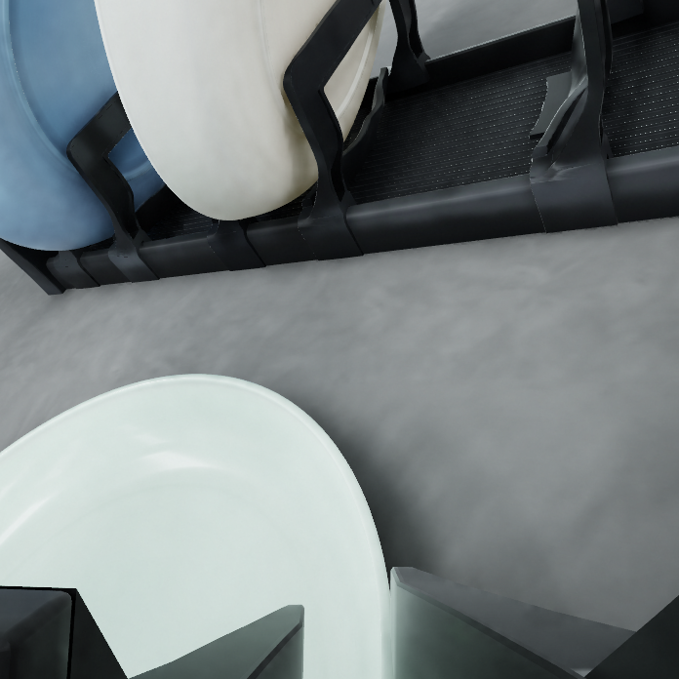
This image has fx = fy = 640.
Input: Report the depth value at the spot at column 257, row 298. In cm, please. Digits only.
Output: 26.9
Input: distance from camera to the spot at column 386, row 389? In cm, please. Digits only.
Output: 19.8
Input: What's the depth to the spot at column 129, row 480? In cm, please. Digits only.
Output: 21.6
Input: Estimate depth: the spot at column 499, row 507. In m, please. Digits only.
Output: 0.154
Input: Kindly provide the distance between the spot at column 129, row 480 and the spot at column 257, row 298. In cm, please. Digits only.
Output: 9.2
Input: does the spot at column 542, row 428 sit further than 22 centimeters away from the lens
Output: Nope.
